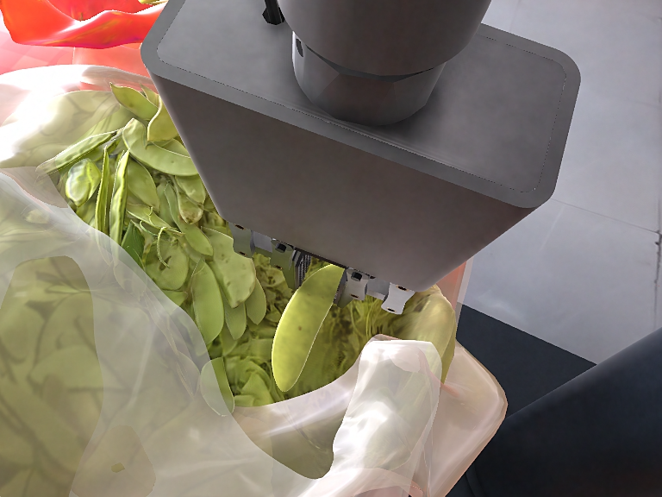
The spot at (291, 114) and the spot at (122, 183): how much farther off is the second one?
262 mm

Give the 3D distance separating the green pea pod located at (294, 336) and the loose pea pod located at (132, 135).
237 mm

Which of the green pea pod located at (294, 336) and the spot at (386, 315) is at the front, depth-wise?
the green pea pod located at (294, 336)

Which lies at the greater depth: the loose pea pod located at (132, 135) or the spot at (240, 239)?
the loose pea pod located at (132, 135)

